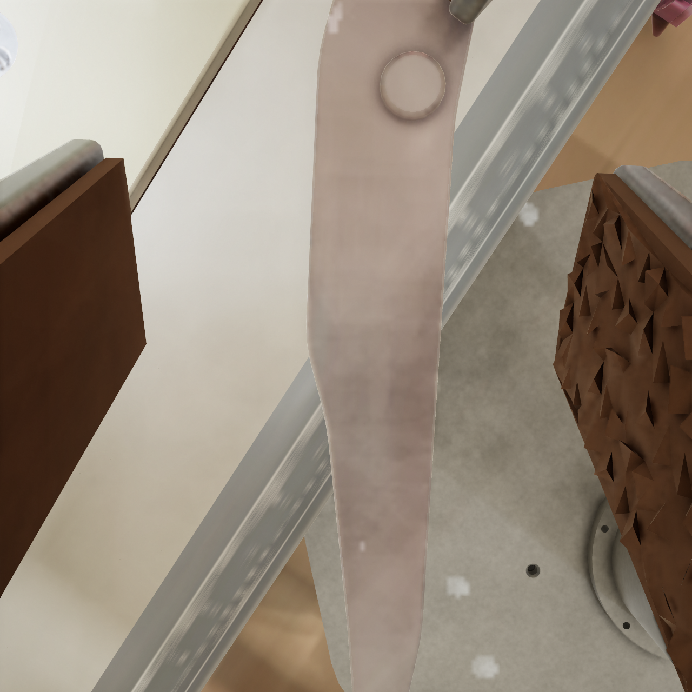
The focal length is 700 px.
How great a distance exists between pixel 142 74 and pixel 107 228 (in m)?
0.20

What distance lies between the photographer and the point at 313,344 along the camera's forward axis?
113mm

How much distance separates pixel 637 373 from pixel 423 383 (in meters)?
0.05

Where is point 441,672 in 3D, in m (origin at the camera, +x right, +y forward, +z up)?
(0.086, 0.634, -0.294)

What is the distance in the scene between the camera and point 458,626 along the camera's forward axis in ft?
2.07

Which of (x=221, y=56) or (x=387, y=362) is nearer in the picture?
(x=387, y=362)

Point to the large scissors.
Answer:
(373, 197)

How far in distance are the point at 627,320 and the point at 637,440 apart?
11 millimetres

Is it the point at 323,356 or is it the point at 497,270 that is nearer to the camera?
the point at 323,356

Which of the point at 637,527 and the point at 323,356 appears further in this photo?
the point at 323,356

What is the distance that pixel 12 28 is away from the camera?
0.25m

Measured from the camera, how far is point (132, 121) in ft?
0.81

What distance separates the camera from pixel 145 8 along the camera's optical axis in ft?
0.80

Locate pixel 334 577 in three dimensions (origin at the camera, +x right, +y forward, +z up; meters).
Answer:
(-0.010, 0.629, -0.206)

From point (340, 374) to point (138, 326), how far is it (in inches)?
1.44

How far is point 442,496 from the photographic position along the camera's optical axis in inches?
24.44

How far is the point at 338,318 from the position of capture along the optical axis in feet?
0.37

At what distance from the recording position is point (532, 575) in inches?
24.64
